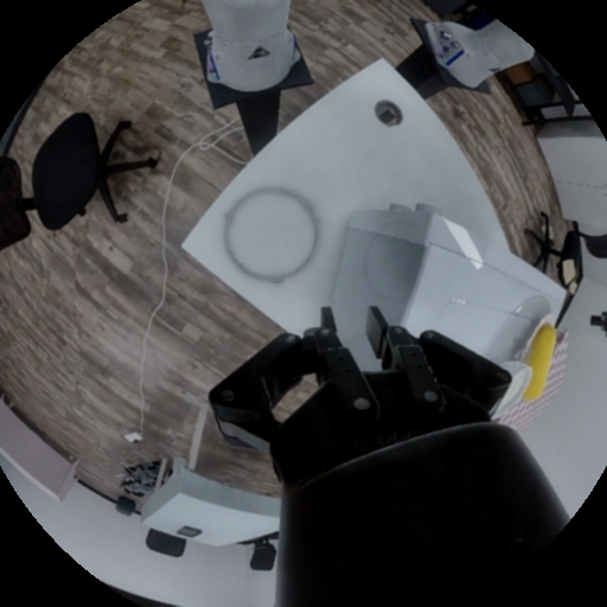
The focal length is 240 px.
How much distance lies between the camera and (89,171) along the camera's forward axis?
52.8 centimetres

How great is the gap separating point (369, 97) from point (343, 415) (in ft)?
1.77

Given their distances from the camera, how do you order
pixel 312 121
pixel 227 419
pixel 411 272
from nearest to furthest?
1. pixel 227 419
2. pixel 411 272
3. pixel 312 121

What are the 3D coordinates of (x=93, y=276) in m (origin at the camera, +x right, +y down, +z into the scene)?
(-1.313, -0.166, 1.062)

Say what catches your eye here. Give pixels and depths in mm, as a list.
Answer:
- thin grey ring (308, 209): 411 mm
- white bowl (512, 366): 239 mm
- yellow corn cob (541, 358): 249 mm

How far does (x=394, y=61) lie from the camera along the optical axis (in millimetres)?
804

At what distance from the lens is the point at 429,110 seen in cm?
35.4

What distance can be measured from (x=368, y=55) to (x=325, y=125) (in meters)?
1.22

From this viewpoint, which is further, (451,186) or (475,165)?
(475,165)

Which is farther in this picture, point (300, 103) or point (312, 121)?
point (300, 103)

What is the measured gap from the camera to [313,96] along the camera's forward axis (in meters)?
0.89

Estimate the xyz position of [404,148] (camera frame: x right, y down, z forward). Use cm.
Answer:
(21.1, -32.2, 38.9)

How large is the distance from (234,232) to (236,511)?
1.38 metres

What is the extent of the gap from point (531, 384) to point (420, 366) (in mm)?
429

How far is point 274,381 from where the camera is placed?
0.336 ft

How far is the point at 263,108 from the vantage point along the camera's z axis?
489 millimetres

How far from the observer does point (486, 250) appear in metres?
0.21

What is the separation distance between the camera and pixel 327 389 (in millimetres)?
86
